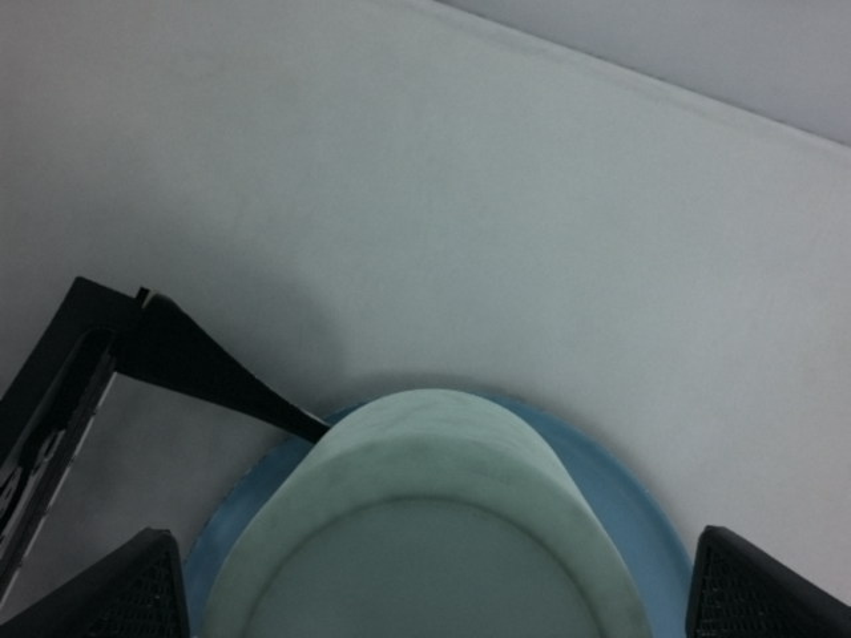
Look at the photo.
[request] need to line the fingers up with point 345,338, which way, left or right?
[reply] left
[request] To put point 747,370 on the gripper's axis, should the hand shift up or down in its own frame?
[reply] down
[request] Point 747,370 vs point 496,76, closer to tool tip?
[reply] point 747,370
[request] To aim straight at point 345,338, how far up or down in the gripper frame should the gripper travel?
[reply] up 0.2 centimetres
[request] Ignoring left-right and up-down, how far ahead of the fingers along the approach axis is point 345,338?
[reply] 12.6 centimetres
